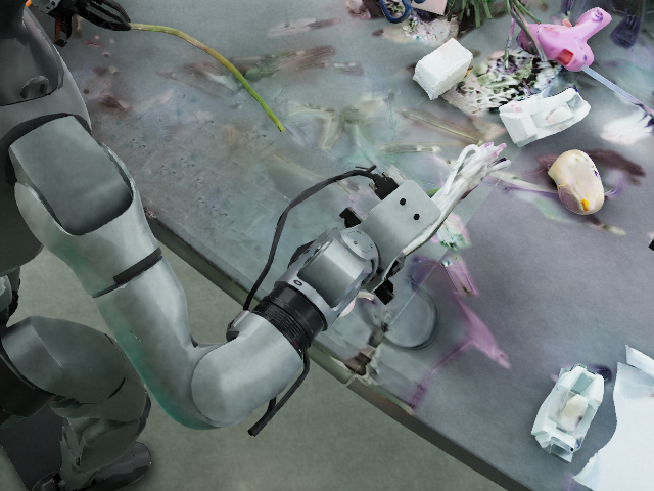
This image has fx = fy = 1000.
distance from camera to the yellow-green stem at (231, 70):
46.8 inches
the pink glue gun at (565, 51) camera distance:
51.7 inches
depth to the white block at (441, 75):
48.4 inches
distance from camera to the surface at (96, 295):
30.2 inches
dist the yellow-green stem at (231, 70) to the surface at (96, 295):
19.4 inches
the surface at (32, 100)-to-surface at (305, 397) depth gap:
42.9 inches
